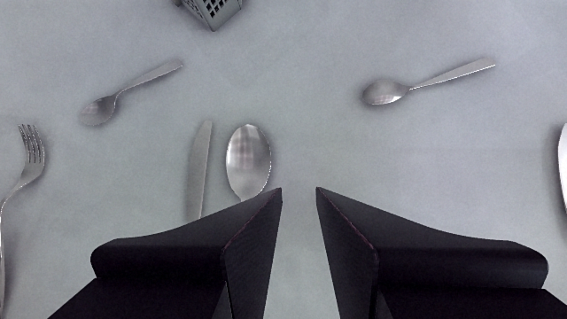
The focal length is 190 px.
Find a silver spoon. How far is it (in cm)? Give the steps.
Position in the image: (239, 164)
Edges: (226, 163), (270, 163)
Span in the image = 270 − 226 = 44 px
Actual span ≈ 4.4 cm
Distance from the camera = focal length × actual span / span in the image = 190 × 4.4 / 44 = 19.0 cm
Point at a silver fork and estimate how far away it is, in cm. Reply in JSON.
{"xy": [32, 167], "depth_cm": 20.6}
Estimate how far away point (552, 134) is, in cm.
17.1
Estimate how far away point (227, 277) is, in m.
0.039
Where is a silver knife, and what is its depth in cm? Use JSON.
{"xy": [198, 190], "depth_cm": 18.5}
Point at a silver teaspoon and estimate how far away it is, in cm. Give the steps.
Position in the image: (392, 94)
Edges: (362, 97), (496, 63)
Span in the image = √((496 − 362)² + (97 − 63)²) = 138 px
Actual span ≈ 12.6 cm
Distance from the camera = focal length × actual span / span in the image = 190 × 12.6 / 138 = 17.3 cm
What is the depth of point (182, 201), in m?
0.189
